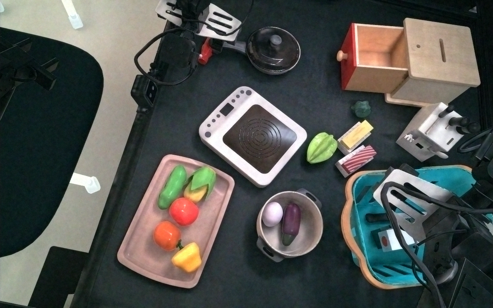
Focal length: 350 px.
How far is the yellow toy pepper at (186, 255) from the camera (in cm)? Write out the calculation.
True size ~ 4.3 cm
Edges: (178, 251), (201, 263)
Size in pixels = sqrt((201 - 178)**2 + (263 - 251)**2) = 26 px
Depth = focal length * true size / size in pixels = 350 * 4.3 / 26 = 57.9 cm
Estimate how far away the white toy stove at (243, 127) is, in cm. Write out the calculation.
True size ~ 17.8 cm
Edges: (217, 106), (286, 163)
Size in pixels = sqrt((286 - 217)**2 + (163 - 106)**2) = 89 px
Depth = focal length * true size / size in pixels = 350 * 17.8 / 89 = 70.0 cm
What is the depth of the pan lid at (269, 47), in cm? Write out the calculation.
True size ~ 11.9 cm
Edges: (248, 37), (296, 61)
Size in pixels = sqrt((296 - 248)**2 + (61 - 37)**2) = 54 px
Depth = focal length * true size / size in pixels = 350 * 11.9 / 54 = 77.1 cm
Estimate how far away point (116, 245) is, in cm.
61.1
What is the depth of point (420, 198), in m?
0.335
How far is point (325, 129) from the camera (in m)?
0.743
